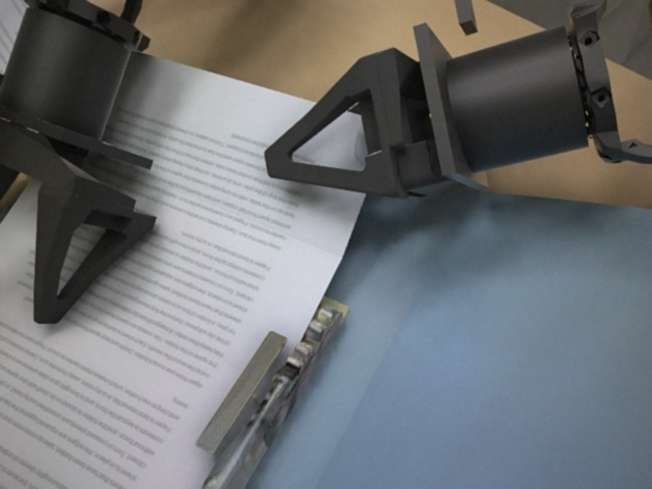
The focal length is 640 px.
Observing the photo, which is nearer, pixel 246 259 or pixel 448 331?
pixel 448 331

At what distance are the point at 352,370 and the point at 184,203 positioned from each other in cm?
13.9

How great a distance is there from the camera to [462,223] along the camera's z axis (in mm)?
370

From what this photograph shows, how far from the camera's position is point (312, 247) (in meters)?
0.343

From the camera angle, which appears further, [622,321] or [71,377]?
[71,377]

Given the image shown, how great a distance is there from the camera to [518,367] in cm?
29.6

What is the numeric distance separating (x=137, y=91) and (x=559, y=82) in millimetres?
251

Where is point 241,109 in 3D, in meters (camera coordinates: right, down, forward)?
(-0.049, -0.078, 0.368)

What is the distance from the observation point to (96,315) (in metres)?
0.349

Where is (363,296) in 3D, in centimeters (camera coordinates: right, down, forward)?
(2.0, 2.9, 34.8)

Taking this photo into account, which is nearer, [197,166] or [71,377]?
[71,377]

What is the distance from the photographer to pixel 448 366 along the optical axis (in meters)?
0.309

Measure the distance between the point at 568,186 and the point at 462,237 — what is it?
0.078 meters

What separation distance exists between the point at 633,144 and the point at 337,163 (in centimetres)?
14.4

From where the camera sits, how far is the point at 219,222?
1.184ft

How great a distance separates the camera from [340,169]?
30.7cm

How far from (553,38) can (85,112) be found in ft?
0.780

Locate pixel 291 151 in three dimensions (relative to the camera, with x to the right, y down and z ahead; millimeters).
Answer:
(-18, -48, 328)

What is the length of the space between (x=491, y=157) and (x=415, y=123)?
6.0 cm

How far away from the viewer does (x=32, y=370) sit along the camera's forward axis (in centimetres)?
33.0

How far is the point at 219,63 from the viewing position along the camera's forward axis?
0.487 metres

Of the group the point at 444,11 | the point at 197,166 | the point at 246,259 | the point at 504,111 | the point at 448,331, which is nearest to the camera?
the point at 504,111

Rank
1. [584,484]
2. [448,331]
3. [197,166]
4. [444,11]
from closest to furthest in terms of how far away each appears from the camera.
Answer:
[584,484] → [448,331] → [197,166] → [444,11]
